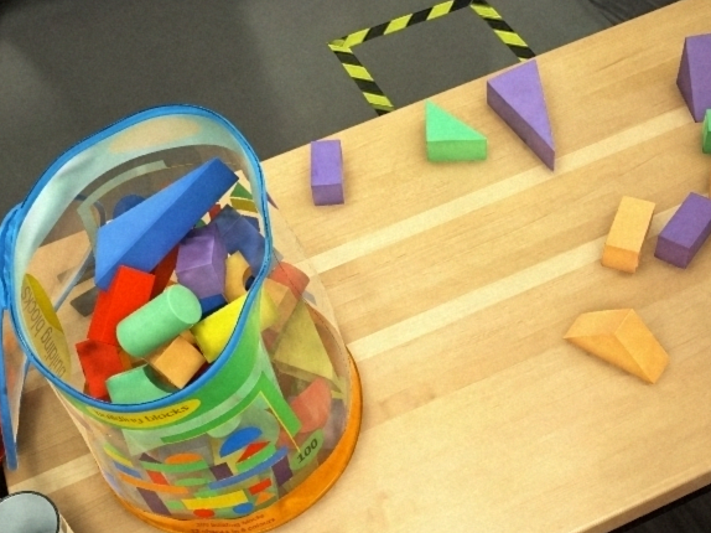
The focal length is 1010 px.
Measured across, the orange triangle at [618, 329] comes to 6 cm.
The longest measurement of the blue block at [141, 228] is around 16 cm.
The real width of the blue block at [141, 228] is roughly 5 cm.
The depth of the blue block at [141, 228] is 95 cm.
